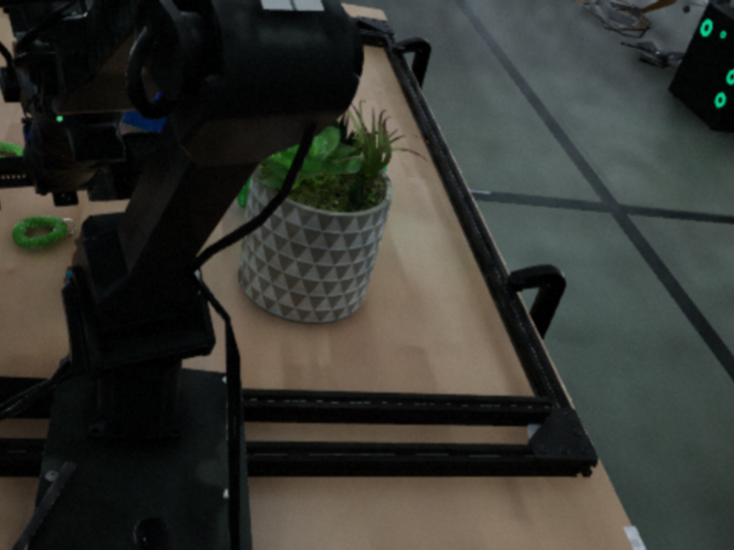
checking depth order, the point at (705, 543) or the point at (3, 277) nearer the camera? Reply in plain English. Pretty sure it's the point at (3, 277).
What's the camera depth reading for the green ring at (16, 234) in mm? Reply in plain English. Roughly 781 mm.
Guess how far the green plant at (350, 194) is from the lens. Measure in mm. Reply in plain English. Estimated at 718 mm.
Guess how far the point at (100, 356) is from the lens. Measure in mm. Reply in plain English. 529 mm.
